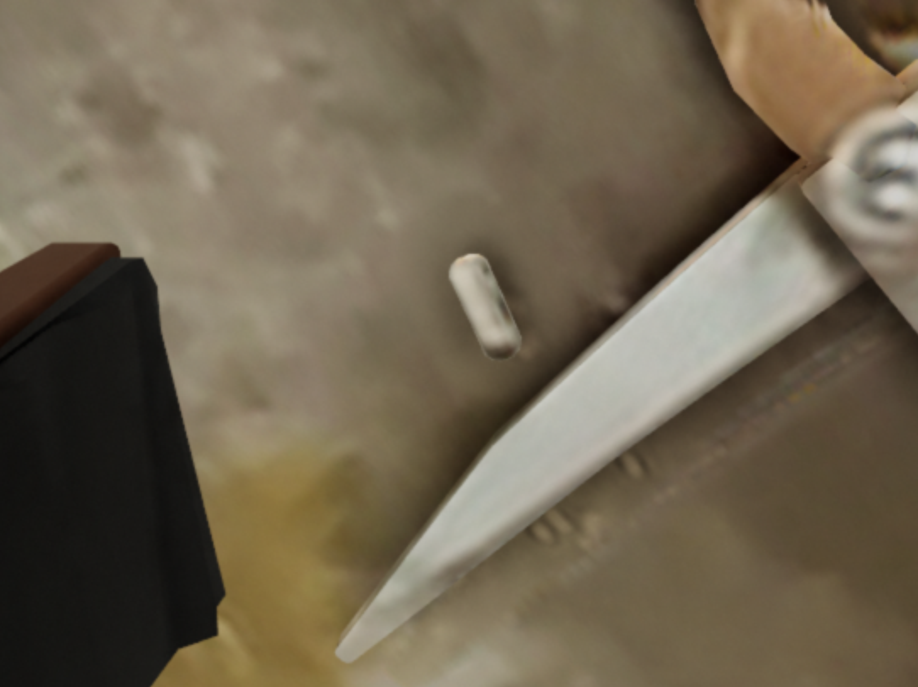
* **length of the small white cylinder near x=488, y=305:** 1.4 cm.
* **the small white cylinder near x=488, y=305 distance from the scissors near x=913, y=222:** 5.0 cm.
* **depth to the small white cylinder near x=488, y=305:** 13.2 cm.
